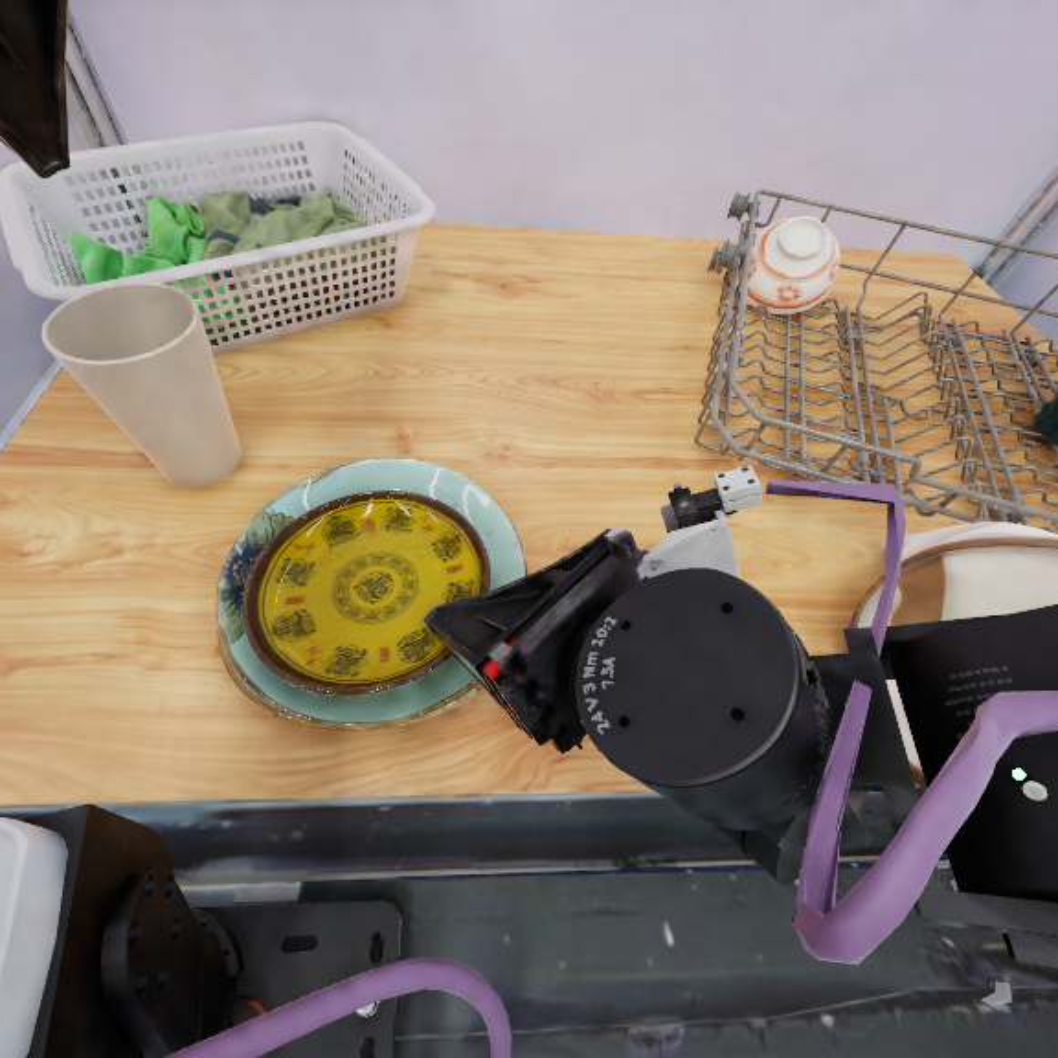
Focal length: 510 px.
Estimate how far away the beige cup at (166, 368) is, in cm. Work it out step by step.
Real span ≈ 8.5 cm
Opposite edges: (112, 419), (205, 333)
Span in the image = sqrt((205 - 112)^2 + (419 - 333)^2) = 127 px
Depth = focal length * real span / span in the image = 510 * 8.5 / 127 = 34.1 cm
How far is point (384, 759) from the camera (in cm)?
30.5
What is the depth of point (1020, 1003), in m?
0.257
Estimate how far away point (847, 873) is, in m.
0.287
